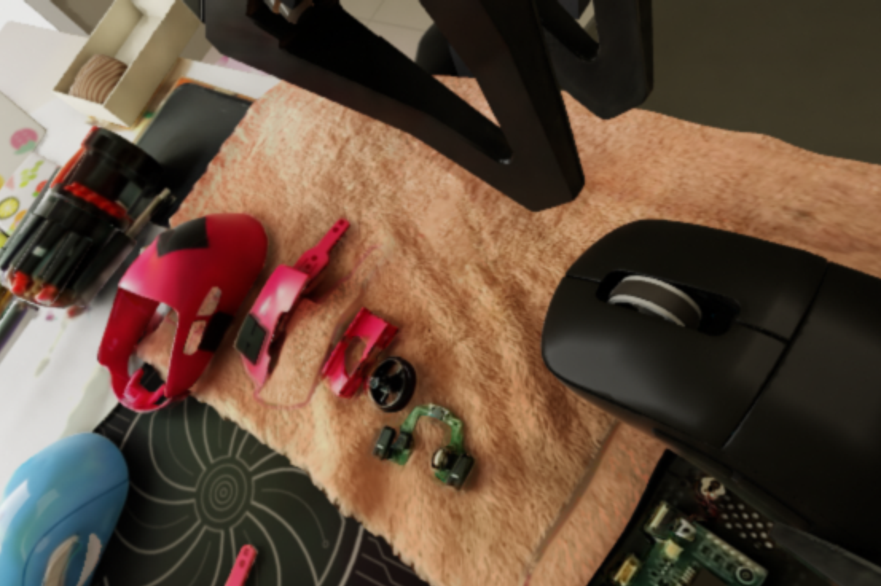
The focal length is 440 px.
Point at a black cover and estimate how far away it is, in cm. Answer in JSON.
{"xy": [684, 255], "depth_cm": 11.6}
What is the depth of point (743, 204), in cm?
18.3
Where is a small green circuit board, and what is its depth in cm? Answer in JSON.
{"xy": [456, 462], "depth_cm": 17.2}
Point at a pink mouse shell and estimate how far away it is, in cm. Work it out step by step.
Pixel: (184, 260)
Opposite edges: (119, 402), (225, 213)
Apparent size = sqrt((225 - 119)^2 + (402 - 213)^2) = 217 px
Real size: about 11.7 cm
Depth = focal length * real size / apparent size = 440 * 11.7 / 217 = 23.7 cm
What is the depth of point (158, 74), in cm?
33.5
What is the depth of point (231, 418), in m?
0.22
